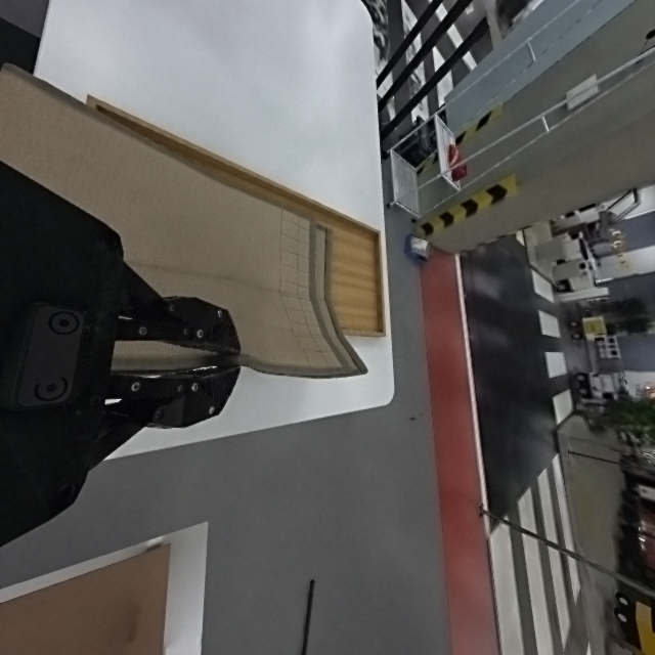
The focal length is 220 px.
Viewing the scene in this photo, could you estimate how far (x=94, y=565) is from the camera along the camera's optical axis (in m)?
0.729

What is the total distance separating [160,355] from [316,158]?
1.681 ft

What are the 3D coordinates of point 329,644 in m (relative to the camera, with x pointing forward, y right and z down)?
(1.147, 0.008, 1.667)

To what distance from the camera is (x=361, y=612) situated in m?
1.284

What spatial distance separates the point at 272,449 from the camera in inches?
43.90

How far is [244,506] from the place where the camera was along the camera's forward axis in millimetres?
1007

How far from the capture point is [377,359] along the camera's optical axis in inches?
19.96

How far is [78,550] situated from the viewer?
28.11 inches

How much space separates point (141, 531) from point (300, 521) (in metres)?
0.696

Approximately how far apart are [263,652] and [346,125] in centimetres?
203.6

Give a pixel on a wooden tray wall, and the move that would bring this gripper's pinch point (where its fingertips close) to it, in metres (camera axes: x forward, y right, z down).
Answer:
(187,147), offset (0.119, -0.117, -0.287)

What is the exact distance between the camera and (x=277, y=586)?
1043 mm

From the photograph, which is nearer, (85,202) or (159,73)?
(85,202)

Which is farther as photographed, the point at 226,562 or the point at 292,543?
the point at 292,543

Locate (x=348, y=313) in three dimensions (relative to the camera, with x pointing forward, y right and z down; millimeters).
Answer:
(464, 45, -29)

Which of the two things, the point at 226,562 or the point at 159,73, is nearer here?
the point at 159,73

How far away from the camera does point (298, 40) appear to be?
497mm

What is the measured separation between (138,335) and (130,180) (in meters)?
0.302
